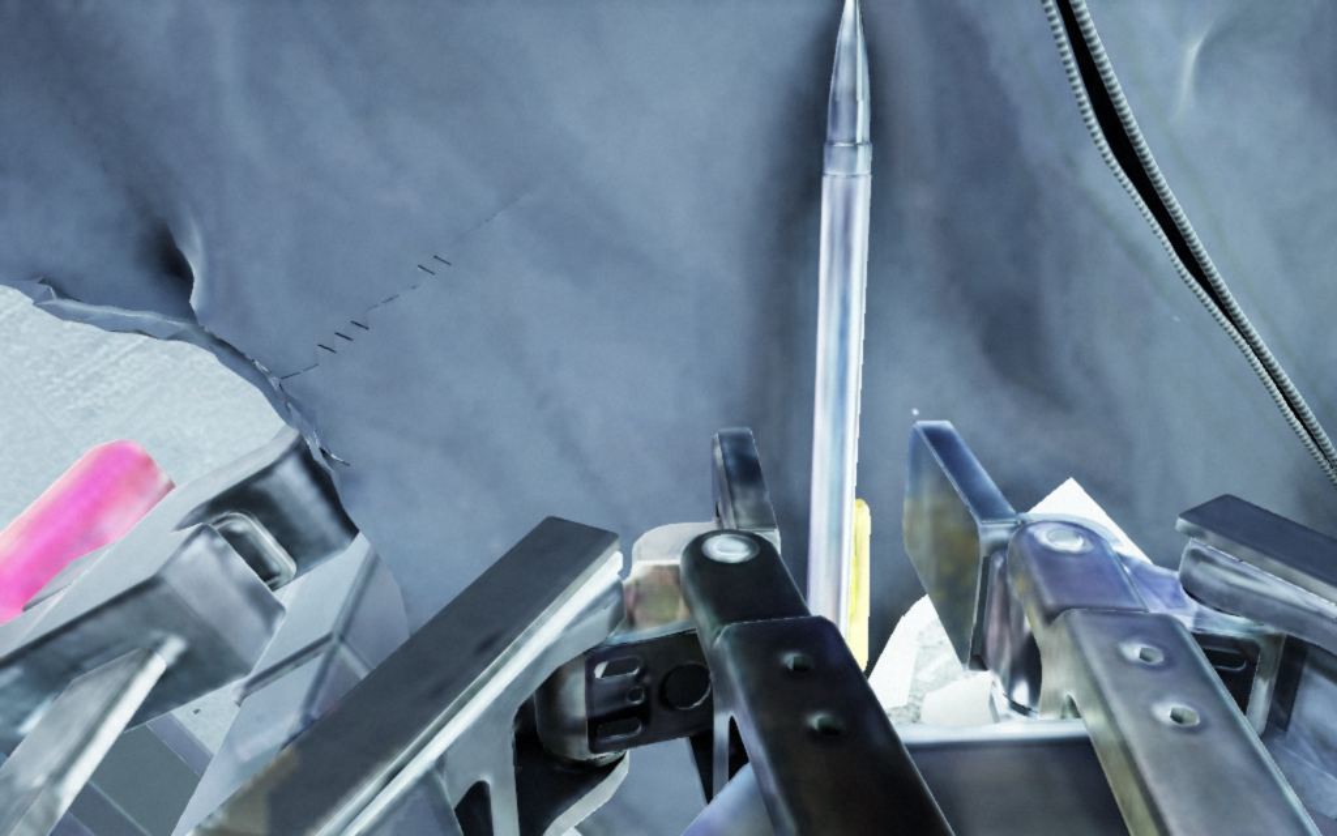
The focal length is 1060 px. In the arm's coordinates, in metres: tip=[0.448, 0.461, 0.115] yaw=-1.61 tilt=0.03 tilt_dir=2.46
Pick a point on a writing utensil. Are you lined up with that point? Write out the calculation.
Writing utensil: pixel (837, 308)
Going straight down, the gripper lands at: (803, 408)
Error right in the picture ≈ 0.003 m
Error up in the picture ≈ 0.024 m
Picture right, in the arm's axes = (cos(yaw), sin(yaw)) = (cos(-1.61), sin(-1.61)) = (-0.039, -0.999)
Picture up, in the arm's axes = (-sin(yaw), cos(yaw)) = (0.999, -0.039)
Move = error right × picture right + error up × picture up = 0.003 × (-0.039, -0.999) + 0.024 × (0.999, -0.039) = (0.024, -0.004) m
Goal = tip + move = (0.448, 0.461) + (0.024, -0.004) = (0.472, 0.457) m
Length of the move = √(0.024² + (-0.004)²) = 0.024 m
Lined up (within 0.02 m)? 0.024 ≥ 0.02, so no
